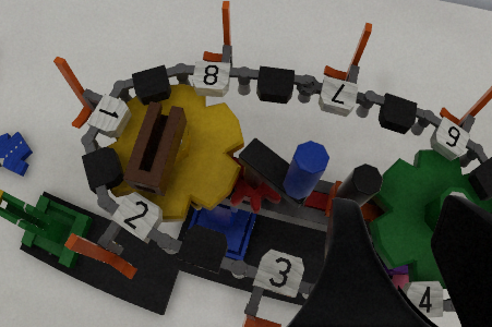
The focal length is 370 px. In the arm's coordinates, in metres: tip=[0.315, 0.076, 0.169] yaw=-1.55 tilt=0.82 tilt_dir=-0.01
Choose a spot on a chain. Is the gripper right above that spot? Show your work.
Chain: at (280, 266)
Spot straight below the gripper: (297, 275)
Offset right in the image ~ -0.029 m
Offset up in the image ~ -0.007 m, ignoring height (the point only appears above the landing spot because of the viewpoint)
Image right, in the arm's axes = (cos(yaw), sin(yaw)) = (cos(-1.55), sin(-1.55)) = (0.021, -1.000)
Image up, in the arm's axes = (-sin(yaw), cos(yaw)) = (1.000, 0.021)
Move = offset right * image right + offset up * image up = -0.029 * (0.021, -1.000) + (-0.007) * (1.000, 0.021) = (-0.008, 0.029) m
Goal = tip + move = (0.315, 0.076) + (-0.008, 0.029) = (0.307, 0.105) m
Distance to move = sqrt((-0.008)**2 + 0.029**2) = 0.030 m
Lined up (within 0.02 m)? 0.030 >= 0.02, so no
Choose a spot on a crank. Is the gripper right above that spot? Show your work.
Crank: at (309, 162)
Spot straight below the gripper: (297, 275)
Offset right in the image ~ -0.023 m, ignoring height (the point only appears right of the landing spot because of the viewpoint)
Offset up in the image ~ 0.027 m
Image right, in the arm's axes = (cos(yaw), sin(yaw)) = (cos(-1.55), sin(-1.55)) = (0.021, -1.000)
Image up, in the arm's axes = (-sin(yaw), cos(yaw)) = (1.000, 0.021)
Move = offset right * image right + offset up * image up = -0.023 * (0.021, -1.000) + 0.027 * (1.000, 0.021) = (0.027, 0.024) m
Goal = tip + move = (0.315, 0.076) + (0.027, 0.024) = (0.342, 0.100) m
Distance to move = sqrt(0.027**2 + 0.024**2) = 0.036 m
Lined up (within 0.02 m)? 0.036 >= 0.02, so no
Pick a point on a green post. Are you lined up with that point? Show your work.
Green post: at (35, 221)
Spot straight below the gripper: (297, 275)
Offset right in the image ~ -0.228 m
Offset up in the image ~ 0.016 m
Image right, in the arm's axes = (cos(yaw), sin(yaw)) = (cos(-1.55), sin(-1.55)) = (0.021, -1.000)
Image up, in the arm's axes = (-sin(yaw), cos(yaw)) = (1.000, 0.021)
Move = offset right * image right + offset up * image up = -0.228 * (0.021, -1.000) + 0.016 * (1.000, 0.021) = (0.011, 0.228) m
Goal = tip + move = (0.315, 0.076) + (0.011, 0.228) = (0.326, 0.304) m
Distance to move = sqrt(0.011**2 + 0.228**2) = 0.228 m
Lined up (within 0.02 m)? 0.228 >= 0.02, so no
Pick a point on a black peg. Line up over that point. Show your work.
Black peg: at (360, 185)
Spot straight below the gripper: (297, 275)
Offset right in the image ~ 0.007 m
Offset up in the image ~ 0.030 m
Image right, in the arm's axes = (cos(yaw), sin(yaw)) = (cos(-1.55), sin(-1.55)) = (0.021, -1.000)
Image up, in the arm's axes = (-sin(yaw), cos(yaw)) = (1.000, 0.021)
Move = offset right * image right + offset up * image up = 0.007 * (0.021, -1.000) + 0.030 * (1.000, 0.021) = (0.030, -0.006) m
Goal = tip + move = (0.315, 0.076) + (0.030, -0.006) = (0.345, 0.070) m
Distance to move = sqrt(0.030**2 + (-0.006)**2) = 0.031 m
Already lined up (within 0.02 m)? 0.031 >= 0.02, so no
